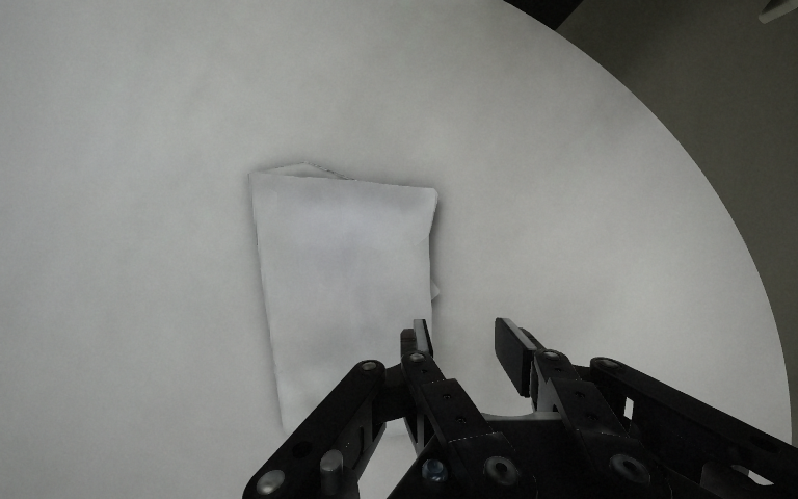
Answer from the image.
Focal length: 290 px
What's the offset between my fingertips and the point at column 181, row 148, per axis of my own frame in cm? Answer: left by 17.5; up by 10.8; forward by 5.5
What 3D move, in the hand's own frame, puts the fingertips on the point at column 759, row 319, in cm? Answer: right by 24.6; down by 1.7; forward by 5.7
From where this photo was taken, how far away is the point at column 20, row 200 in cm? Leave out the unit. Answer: 19.6
